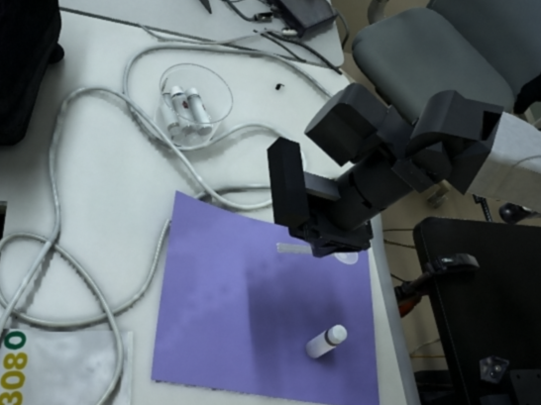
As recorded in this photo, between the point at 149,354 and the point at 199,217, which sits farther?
the point at 199,217

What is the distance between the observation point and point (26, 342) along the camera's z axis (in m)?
0.627

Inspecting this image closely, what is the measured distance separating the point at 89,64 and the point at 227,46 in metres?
0.267

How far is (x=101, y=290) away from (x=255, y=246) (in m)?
0.232

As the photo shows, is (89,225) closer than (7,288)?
No

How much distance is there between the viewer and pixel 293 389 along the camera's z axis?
0.736 meters

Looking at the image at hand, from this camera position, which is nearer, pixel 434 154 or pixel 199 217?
pixel 434 154

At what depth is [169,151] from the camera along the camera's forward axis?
0.851 metres

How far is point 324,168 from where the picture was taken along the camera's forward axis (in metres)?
0.962

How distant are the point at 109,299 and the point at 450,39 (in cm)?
156.4

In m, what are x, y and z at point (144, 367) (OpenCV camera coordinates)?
(-0.154, 0.201, 0.676)

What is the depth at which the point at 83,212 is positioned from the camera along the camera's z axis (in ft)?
2.444

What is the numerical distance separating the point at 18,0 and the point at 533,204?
57.7cm

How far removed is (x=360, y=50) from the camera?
66.24 inches

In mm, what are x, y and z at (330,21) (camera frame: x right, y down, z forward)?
(122, -370, 1148)

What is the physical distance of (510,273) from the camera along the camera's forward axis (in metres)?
0.979

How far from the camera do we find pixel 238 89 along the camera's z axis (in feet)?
3.198

